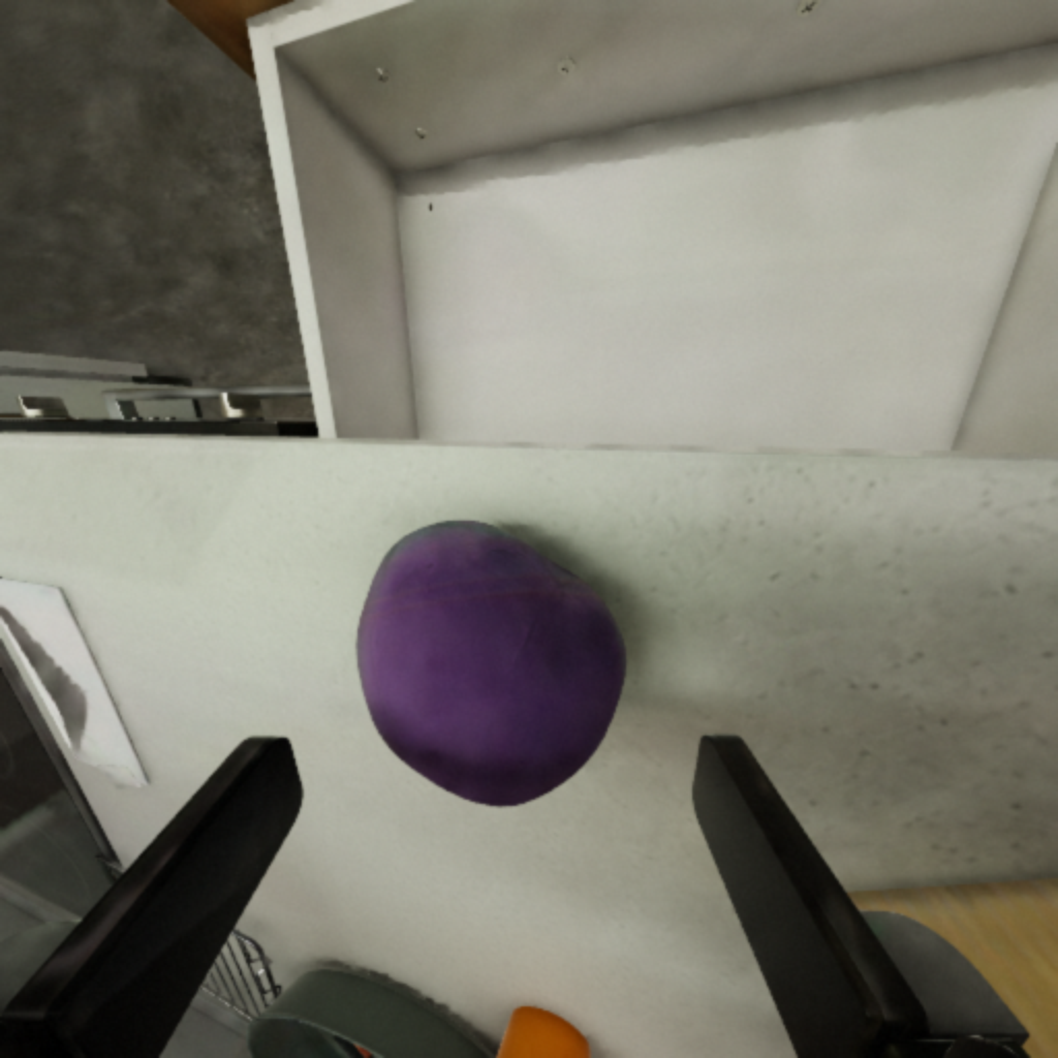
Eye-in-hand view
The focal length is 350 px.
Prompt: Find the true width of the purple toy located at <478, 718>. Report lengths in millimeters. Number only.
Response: 70

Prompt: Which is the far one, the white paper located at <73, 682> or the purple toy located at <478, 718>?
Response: white paper

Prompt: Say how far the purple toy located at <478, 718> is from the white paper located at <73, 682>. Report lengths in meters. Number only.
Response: 0.364

